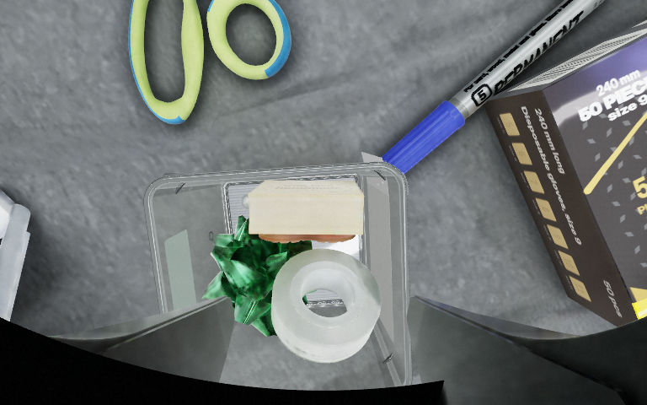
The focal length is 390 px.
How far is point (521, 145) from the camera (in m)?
0.20
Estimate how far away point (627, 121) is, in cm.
16.5
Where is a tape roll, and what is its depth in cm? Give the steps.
Pixel: (325, 265)
Opposite edges: (326, 249), (326, 362)
Apparent span = 362 - 249 = 113 px
Physical span: about 5.5 cm
Depth = focal length * physical span / apparent span = 390 * 5.5 / 113 = 19.0 cm
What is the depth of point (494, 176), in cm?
22.9
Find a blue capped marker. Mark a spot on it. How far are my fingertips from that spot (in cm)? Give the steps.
Where the fingertips would meet: pixel (320, 306), depth: about 13.3 cm
Blue capped marker: pixel (511, 67), depth: about 20.2 cm
Forward = object depth - fingertip depth = 20.2 - 13.3 = 6.9 cm
Right of the fingertips: about 9.8 cm
Down from the fingertips: about -10.5 cm
Total distance = sqrt(forward^2 + right^2 + down^2) = sqrt(6.9^2 + 9.8^2 + (-10.5)^2) = 15.9 cm
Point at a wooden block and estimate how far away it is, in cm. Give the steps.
Pixel: (316, 206)
Opposite edges: (249, 211), (363, 211)
Apparent span = 363 - 249 = 114 px
Physical span: about 5.1 cm
Depth = focal length * physical span / apparent span = 390 * 5.1 / 114 = 17.4 cm
